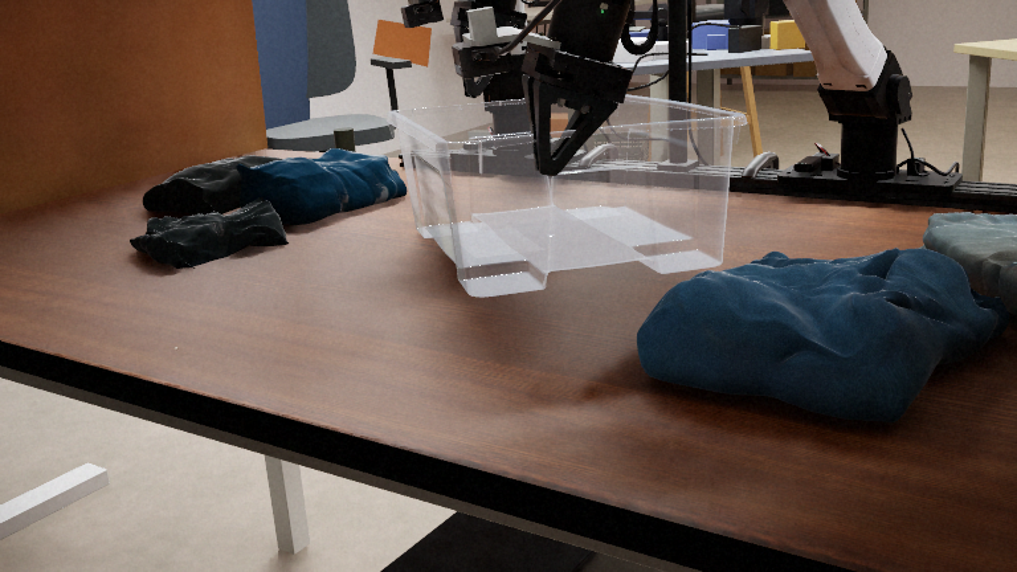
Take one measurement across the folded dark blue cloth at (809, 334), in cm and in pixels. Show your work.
Real span ≈ 26.1 cm
Edge pixels: (637, 334), (1000, 334)
Apparent span = 1000 − 637 = 363 px
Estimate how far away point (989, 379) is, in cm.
71.0
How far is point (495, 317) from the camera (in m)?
0.897
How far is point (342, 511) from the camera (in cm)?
206.3
